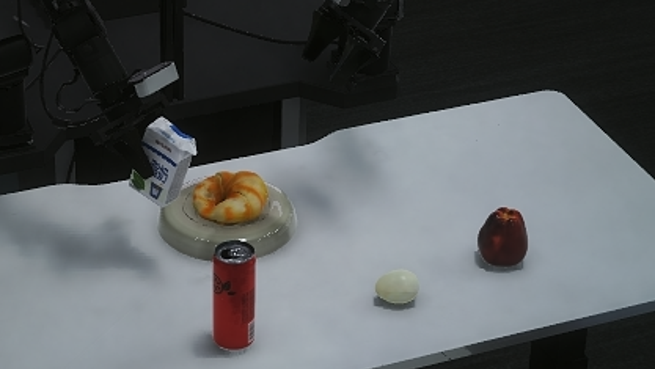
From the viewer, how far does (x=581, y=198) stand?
10.141 feet

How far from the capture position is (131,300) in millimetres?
2827

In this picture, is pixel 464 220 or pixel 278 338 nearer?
pixel 278 338

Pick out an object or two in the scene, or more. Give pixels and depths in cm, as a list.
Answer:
- dark red apple [501, 236]: 288.7 cm
- pale egg [401, 283]: 281.1 cm
- red soda can [230, 281]: 266.7 cm

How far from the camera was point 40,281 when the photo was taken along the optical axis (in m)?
2.859

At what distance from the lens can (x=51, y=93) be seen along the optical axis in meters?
3.277

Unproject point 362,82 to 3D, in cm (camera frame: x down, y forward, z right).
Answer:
(-16.7, 330.1, 5.6)

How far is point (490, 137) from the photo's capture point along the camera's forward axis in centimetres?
324.0

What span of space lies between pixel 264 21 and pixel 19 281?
84.6 cm

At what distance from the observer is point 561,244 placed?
9.784 ft

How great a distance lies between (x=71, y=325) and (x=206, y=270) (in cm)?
22.7

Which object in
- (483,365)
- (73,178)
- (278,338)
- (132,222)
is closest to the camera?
(278,338)

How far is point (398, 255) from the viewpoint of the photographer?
2.944 meters

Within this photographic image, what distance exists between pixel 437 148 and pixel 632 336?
3.386ft

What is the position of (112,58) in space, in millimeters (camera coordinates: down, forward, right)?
(-174, 2807, -299)

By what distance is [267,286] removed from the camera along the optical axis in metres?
2.866

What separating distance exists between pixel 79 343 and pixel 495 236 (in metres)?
0.612

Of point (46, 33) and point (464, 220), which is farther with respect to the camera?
point (46, 33)
